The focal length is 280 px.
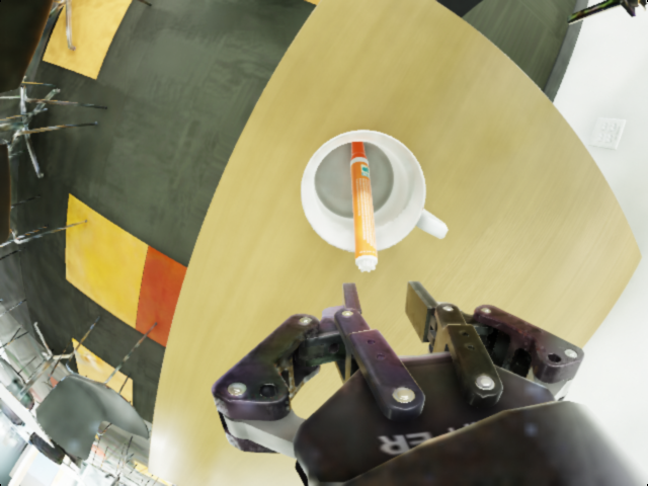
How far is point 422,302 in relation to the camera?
5.28 inches

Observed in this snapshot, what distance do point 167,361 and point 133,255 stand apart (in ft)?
3.377

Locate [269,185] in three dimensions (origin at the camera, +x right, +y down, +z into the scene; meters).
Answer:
(-0.058, -0.061, 0.289)

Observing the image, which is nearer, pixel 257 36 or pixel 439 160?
pixel 439 160

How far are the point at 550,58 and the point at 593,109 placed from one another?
46.2 cm

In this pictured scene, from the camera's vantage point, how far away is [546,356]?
7.3 cm

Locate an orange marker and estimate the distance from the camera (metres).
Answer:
[367,229], 0.204 metres

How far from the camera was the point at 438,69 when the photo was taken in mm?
239

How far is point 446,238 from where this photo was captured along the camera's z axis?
1.011 ft

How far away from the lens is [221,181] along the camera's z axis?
0.287 m

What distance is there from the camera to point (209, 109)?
92.0 cm

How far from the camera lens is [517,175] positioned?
277 mm

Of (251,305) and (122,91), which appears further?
(122,91)

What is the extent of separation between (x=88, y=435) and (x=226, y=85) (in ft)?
6.395

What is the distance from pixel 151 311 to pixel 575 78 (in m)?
2.278

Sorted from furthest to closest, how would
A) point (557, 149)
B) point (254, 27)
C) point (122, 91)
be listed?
point (122, 91)
point (254, 27)
point (557, 149)

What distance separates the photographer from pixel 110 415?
105.3cm

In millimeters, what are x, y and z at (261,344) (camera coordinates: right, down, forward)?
(-23, 37, 95)
